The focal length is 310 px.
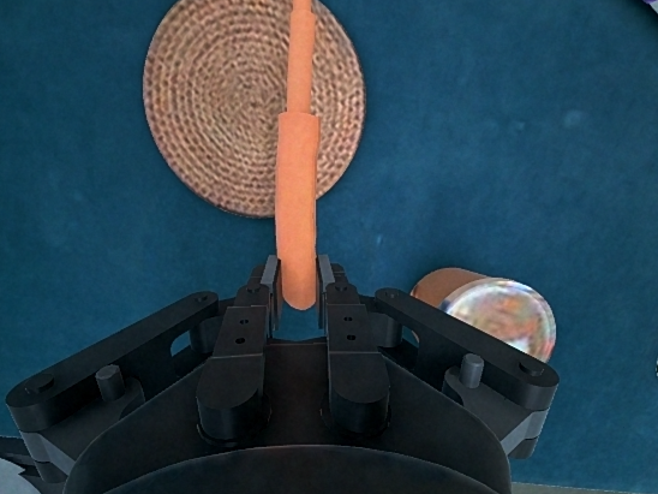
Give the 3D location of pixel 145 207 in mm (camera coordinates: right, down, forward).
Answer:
(-146, -30, 243)

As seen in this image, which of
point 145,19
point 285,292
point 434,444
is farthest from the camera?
point 145,19

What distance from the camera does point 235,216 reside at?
0.250 meters

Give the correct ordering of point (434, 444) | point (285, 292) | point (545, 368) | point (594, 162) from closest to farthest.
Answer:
point (434, 444)
point (545, 368)
point (285, 292)
point (594, 162)

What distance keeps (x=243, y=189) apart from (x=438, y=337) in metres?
0.193

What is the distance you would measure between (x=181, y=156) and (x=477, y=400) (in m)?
0.241

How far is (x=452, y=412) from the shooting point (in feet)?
0.213

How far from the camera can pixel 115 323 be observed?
0.837ft

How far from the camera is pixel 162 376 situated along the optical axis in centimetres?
9.0

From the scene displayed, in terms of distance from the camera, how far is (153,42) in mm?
220

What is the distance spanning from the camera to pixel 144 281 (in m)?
0.252

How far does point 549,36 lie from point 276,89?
0.212 metres

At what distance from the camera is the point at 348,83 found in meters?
0.237

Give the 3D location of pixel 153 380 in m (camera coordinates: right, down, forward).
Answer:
(-0.052, 0.039, 0.087)

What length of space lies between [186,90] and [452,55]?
0.199 metres

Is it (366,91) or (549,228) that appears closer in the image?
(366,91)

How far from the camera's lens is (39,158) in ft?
0.753

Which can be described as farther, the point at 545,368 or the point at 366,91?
the point at 366,91

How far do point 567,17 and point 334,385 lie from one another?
32.8cm

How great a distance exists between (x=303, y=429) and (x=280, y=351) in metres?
0.026

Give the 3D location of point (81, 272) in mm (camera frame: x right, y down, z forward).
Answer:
(-203, 21, 246)

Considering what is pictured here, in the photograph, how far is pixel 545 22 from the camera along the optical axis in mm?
249

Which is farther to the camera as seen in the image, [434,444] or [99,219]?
[99,219]
